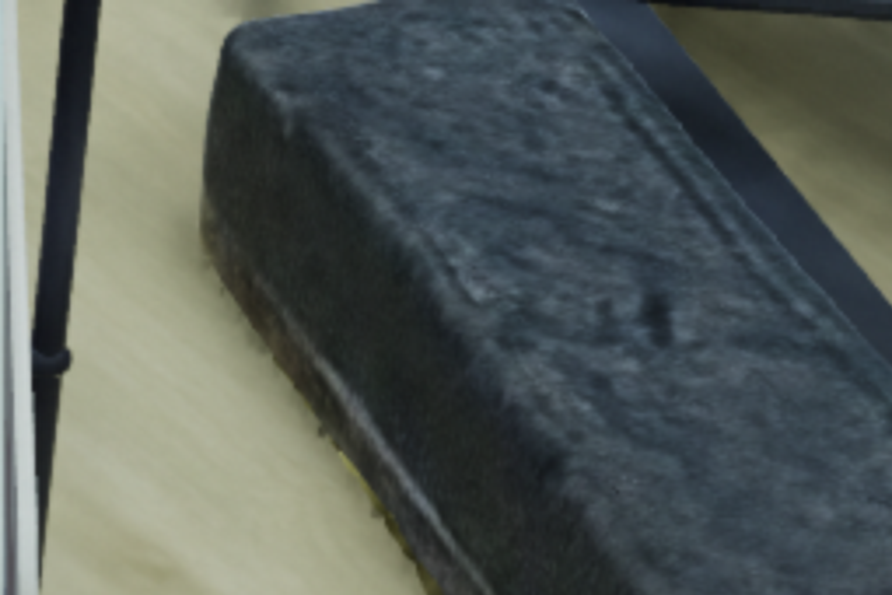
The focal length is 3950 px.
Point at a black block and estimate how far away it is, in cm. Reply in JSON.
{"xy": [564, 449], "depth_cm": 41.8}
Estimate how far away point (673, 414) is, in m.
0.424
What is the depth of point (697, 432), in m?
0.422
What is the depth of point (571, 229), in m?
0.448
